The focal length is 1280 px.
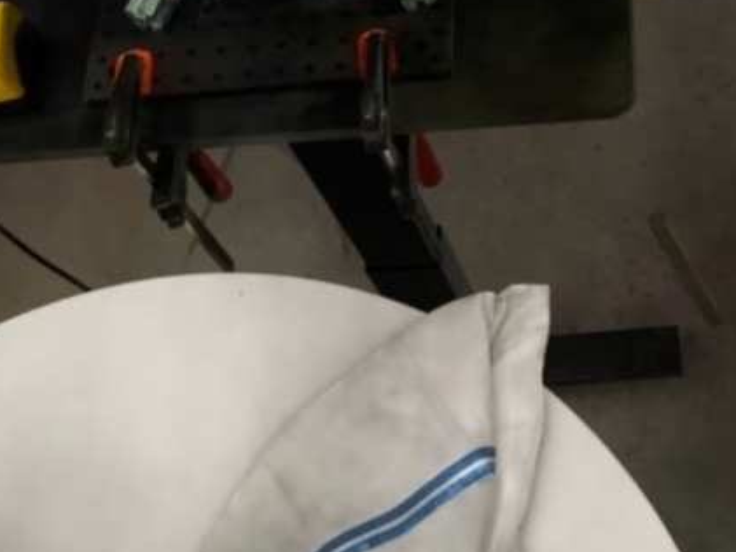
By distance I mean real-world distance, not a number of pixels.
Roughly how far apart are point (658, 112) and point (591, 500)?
1.03m

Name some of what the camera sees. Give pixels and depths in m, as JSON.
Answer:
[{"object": "white towel", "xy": [392, 441], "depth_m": 1.024}]

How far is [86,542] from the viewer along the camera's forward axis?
1.08m

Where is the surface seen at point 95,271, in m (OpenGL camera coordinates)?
(-0.407, 0.010, -2.027)

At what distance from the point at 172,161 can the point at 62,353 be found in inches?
7.90

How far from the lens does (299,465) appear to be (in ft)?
3.41

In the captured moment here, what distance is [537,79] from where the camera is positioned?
0.98m

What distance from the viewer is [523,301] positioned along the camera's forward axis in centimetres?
106.0

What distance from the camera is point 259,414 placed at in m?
1.09

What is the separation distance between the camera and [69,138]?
107.1cm

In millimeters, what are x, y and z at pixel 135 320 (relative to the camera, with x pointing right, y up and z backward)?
(-197, -36, -1152)

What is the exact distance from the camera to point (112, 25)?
1.09 m

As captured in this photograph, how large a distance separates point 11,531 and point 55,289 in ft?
3.17

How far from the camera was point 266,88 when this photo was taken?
1032 millimetres

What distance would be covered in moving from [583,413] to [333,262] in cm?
44.2
